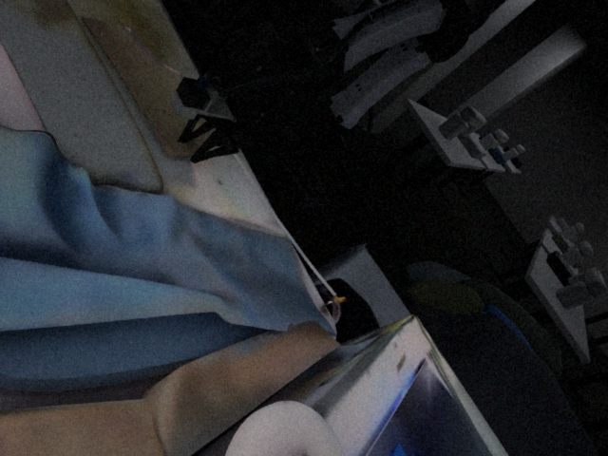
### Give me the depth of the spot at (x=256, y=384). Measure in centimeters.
approximately 35.5 centimeters

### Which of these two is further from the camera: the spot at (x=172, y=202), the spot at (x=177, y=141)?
the spot at (x=177, y=141)

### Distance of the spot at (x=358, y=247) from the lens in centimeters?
approximately 107.6 centimeters

